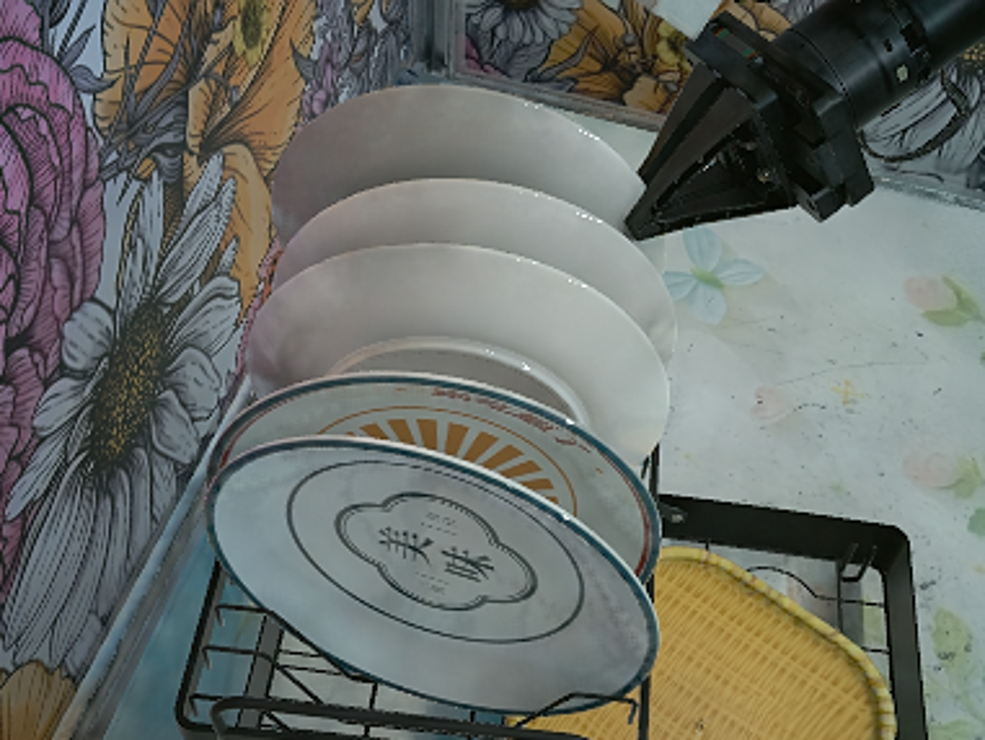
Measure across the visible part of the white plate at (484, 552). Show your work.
Physical size ~ 19.7 cm
Opposite edges: (209, 486), (653, 664)
Size in the image = sqrt((653 - 209)**2 + (664 - 486)**2) = 478 px
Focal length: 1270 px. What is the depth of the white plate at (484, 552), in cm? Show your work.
Depth = focal length * physical size / size in the image = 1270 * 19.7 / 478 = 52.3 cm
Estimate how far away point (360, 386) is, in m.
0.496
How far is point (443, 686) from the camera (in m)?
0.605
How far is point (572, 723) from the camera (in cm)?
75.3
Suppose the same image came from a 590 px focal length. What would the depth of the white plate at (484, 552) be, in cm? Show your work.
Depth = focal length * physical size / size in the image = 590 * 19.7 / 478 = 24.3 cm
